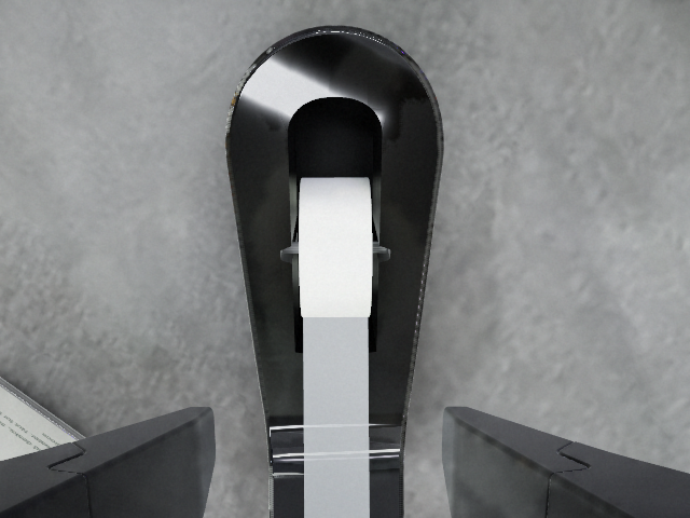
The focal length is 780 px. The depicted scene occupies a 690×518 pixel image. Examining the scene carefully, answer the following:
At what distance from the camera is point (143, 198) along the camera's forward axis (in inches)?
10.64

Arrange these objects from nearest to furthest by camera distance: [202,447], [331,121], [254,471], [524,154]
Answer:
[202,447] < [331,121] < [524,154] < [254,471]

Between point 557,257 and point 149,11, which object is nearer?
point 149,11

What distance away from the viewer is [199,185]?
26.9cm

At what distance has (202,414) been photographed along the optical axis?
12.8 centimetres

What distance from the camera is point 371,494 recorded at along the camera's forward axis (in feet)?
0.805

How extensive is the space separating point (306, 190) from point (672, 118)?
5.29 inches

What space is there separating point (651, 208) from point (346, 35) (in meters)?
0.137

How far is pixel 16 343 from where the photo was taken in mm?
284

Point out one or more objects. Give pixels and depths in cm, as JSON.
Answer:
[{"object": "tape roll", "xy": [328, 225], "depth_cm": 20.9}]

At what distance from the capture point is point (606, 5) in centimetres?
25.5

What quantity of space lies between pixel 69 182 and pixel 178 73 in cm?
5.3

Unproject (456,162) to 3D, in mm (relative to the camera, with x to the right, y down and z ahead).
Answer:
(38, -33, 269)

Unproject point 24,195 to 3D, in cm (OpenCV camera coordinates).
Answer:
(-11.0, -2.2, 26.9)

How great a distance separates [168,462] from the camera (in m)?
0.110

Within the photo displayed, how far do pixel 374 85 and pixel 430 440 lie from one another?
0.502ft

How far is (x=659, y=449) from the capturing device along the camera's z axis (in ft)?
0.987

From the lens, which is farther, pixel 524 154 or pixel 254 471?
pixel 254 471
